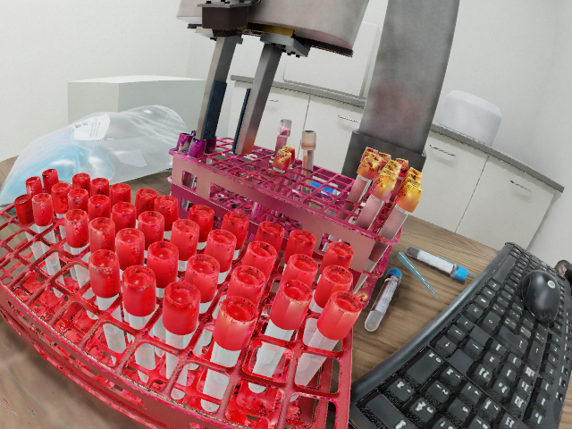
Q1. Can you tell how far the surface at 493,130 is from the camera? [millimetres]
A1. 1040

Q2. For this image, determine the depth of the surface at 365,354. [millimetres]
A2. 175

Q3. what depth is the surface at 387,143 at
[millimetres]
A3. 426

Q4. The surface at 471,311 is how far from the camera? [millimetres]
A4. 192

